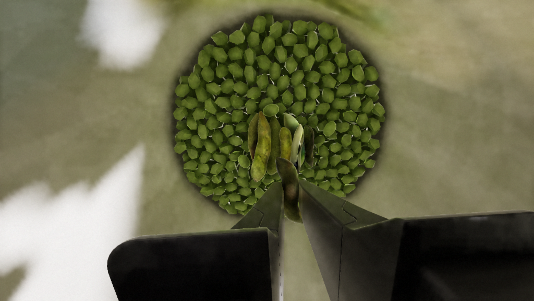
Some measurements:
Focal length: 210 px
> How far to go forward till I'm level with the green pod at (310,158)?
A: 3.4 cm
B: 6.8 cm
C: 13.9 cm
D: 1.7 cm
B
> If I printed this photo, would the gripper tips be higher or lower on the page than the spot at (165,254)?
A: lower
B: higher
B
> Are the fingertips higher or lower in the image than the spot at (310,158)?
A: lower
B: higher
A
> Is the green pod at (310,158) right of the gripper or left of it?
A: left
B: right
B
